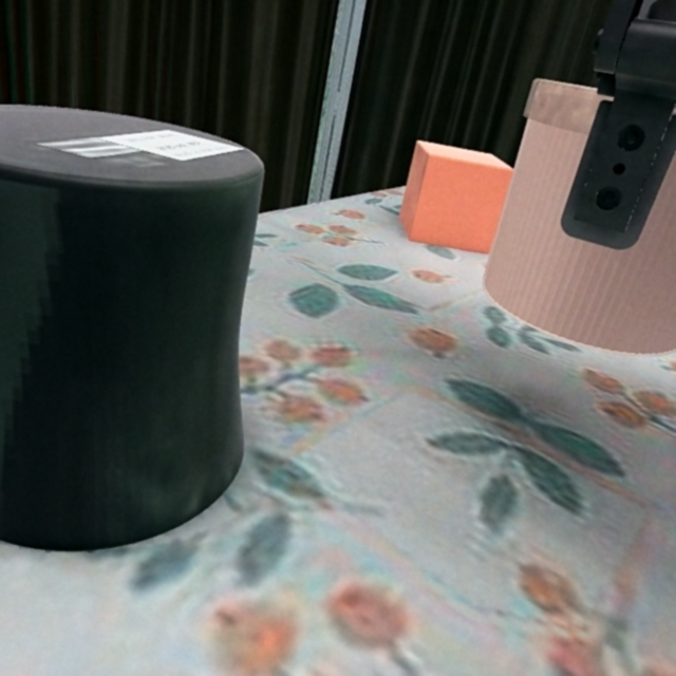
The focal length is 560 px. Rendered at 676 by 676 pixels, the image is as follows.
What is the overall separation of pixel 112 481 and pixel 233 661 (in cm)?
5.2

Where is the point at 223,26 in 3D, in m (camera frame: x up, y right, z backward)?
(0.431, -0.159, -0.778)

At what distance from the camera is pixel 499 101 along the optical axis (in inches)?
38.38

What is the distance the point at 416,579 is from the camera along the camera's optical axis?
157 millimetres

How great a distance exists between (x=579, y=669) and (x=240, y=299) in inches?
5.10

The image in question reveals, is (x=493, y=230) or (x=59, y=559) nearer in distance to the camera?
(x=59, y=559)

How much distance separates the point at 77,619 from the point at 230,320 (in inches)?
3.13

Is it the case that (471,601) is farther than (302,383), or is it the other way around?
(302,383)

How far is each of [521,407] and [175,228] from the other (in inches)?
7.24

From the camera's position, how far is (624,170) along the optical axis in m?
0.153

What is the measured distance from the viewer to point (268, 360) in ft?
0.813

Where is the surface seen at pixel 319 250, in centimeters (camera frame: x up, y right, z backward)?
(6.1, -1.3, -39.0)

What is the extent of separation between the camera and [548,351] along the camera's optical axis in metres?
0.310

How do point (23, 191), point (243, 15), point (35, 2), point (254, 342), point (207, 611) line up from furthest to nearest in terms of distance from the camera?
1. point (243, 15)
2. point (35, 2)
3. point (254, 342)
4. point (207, 611)
5. point (23, 191)

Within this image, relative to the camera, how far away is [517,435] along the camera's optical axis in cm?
23.0

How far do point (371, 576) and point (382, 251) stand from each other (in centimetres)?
29.0

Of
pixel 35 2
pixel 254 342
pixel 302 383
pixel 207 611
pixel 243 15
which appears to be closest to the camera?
pixel 207 611

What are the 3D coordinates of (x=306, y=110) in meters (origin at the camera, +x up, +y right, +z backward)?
(0.367, -0.050, -0.907)

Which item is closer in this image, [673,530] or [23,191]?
[23,191]

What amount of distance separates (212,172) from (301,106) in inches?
32.95

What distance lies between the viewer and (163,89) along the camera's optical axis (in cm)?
77.3

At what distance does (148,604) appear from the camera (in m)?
0.136

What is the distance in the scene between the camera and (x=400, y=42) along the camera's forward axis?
0.901 metres
